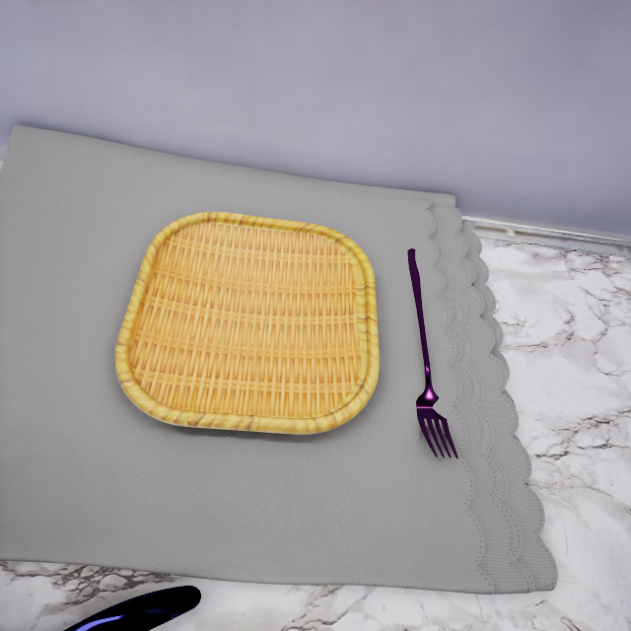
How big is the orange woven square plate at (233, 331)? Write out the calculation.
True span ≈ 19.8 cm
Opposite edges: (125, 314), (377, 331)
Apparent span = √((377 − 125)² + (331 − 314)²) = 253 px
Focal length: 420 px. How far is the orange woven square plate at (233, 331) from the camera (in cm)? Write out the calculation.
Distance from the camera = focal length × true span / apparent span = 420 × 19.8 / 253 = 32.9 cm
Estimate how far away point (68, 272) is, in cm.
35.9
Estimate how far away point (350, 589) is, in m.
0.269
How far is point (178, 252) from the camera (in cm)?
36.6
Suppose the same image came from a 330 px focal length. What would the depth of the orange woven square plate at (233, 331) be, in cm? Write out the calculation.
Distance from the camera = focal length × true span / apparent span = 330 × 19.8 / 253 = 25.8 cm
